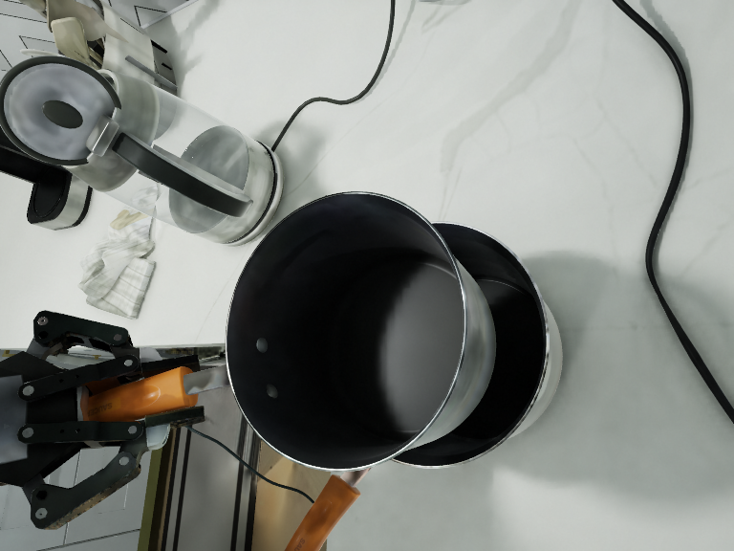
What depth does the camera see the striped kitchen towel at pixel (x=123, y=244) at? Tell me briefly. 0.832m from the camera.
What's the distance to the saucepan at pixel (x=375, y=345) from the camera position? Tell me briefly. Estimated at 0.407m.
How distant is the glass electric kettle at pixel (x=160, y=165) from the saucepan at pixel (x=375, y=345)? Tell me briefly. My estimate is 0.292m.
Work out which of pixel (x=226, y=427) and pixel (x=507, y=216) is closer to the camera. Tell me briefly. pixel (x=507, y=216)
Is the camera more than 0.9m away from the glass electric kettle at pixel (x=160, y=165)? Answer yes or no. No.
